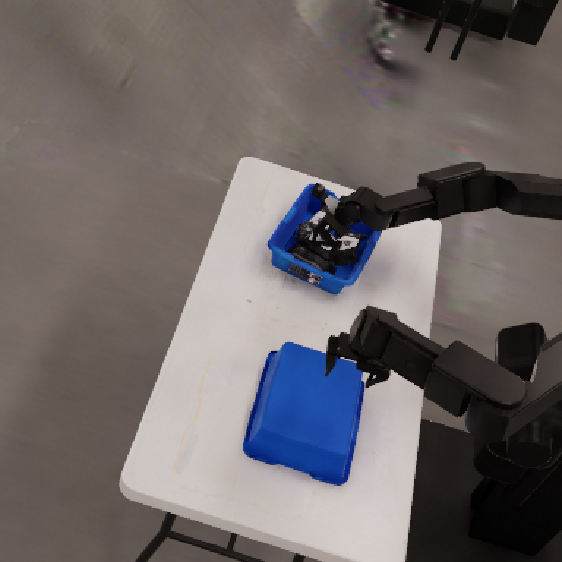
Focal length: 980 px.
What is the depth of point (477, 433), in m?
1.756
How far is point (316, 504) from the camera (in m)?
2.049
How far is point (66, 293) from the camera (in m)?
3.323
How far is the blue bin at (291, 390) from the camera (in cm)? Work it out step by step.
Physical span ≈ 24.1 cm
Opposite edges: (255, 396), (358, 427)
Span in the image = √((358 − 255)² + (427 − 396)²) = 108 px
Distance from the camera = focal length × physical span ÷ span in the image = 980 × 24.1 ÷ 108 = 218.7 cm
